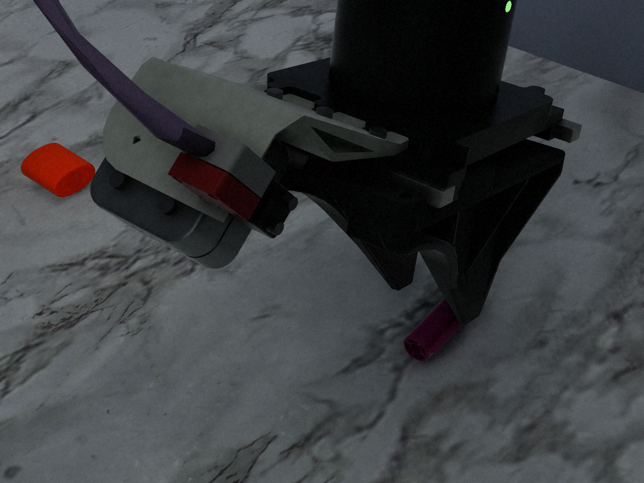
Point x=59, y=205 is at a depth of 19.2 inches.
Of point x=438, y=144 and the magenta pen cap at pixel x=438, y=335, the more distant from the viewpoint is the magenta pen cap at pixel x=438, y=335.
From where the picture was taken, point x=425, y=466 is about 13.7 inches away.
The estimated depth of point x=492, y=269 from the camera is 14.6 inches.
The additional distance from the camera to point x=133, y=327, beyond point x=344, y=216, is 2.6 inches.
The distance from the camera to point x=614, y=376 comes out to 14.7 inches.
The real-world distance between the magenta pen cap at pixel x=438, y=335 and point x=133, y=327 is approximately 5.3 inches.
